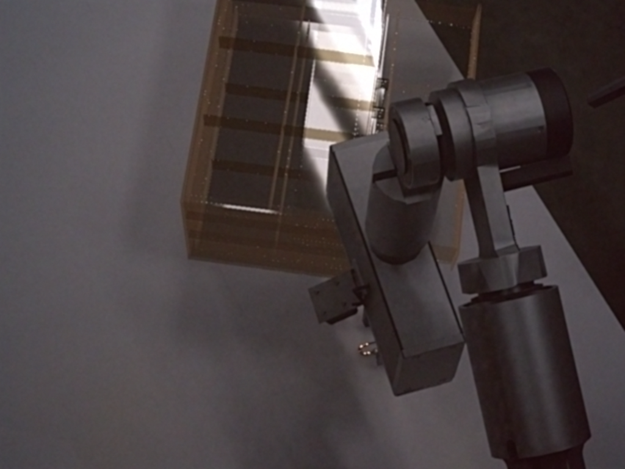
Query: The spot at x=442, y=332 — depth? Roughly is fine. Reply in plain English.
Result: The spot at x=442, y=332 sits about 1.0 m away.
Query: Is the transparent compartment organizer at x=420, y=89 more distant from the camera than 0.6 m?
Result: Yes
Query: If I'm looking through this camera, how far away is the spot at x=19, y=229? Roughly is fine. Reply in plain English.
Result: About 1.2 m from the camera.
